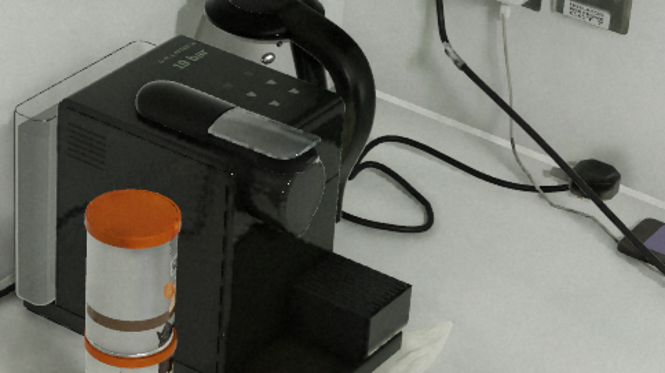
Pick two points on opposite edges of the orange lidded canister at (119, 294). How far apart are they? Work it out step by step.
Actual span: about 7.1 cm
Endpoints: (85, 293), (174, 297)
Span in pixels = sqrt((174 - 85)^2 + (297 - 293)^2) = 89 px
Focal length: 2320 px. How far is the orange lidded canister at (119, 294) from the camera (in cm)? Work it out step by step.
Depth = focal length * actual span / span in pixels = 2320 * 7.1 / 89 = 185.1 cm
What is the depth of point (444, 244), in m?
2.31
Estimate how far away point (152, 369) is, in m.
1.89
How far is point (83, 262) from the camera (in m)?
2.08
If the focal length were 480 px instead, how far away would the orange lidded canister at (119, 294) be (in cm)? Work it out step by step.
Depth = focal length * actual span / span in pixels = 480 * 7.1 / 89 = 38.3 cm
